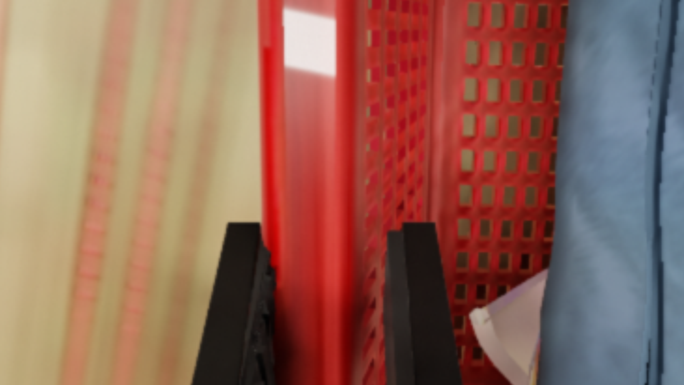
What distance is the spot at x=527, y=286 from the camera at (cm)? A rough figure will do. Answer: 20 cm from the camera.
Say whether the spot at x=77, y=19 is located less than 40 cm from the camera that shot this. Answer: yes
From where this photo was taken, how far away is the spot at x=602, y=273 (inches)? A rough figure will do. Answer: 4 in, roughly.
